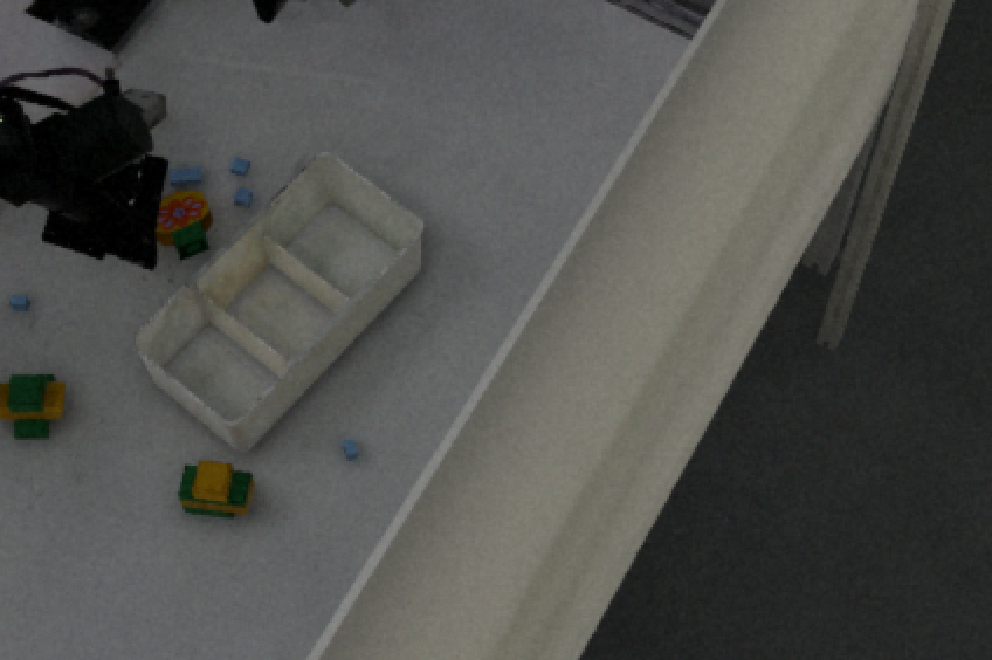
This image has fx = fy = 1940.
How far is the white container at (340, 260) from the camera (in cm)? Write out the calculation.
Physical size ≈ 29.1 cm
Opposite edges: (180, 402), (388, 194)
Size in pixels = √((388 − 180)² + (402 − 194)²) = 294 px
Distance from the camera = focal length × physical size ÷ size in pixels = 1940 × 29.1 ÷ 294 = 192.0 cm
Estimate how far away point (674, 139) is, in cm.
116.0
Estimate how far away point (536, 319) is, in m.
1.027
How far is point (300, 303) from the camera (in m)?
2.005
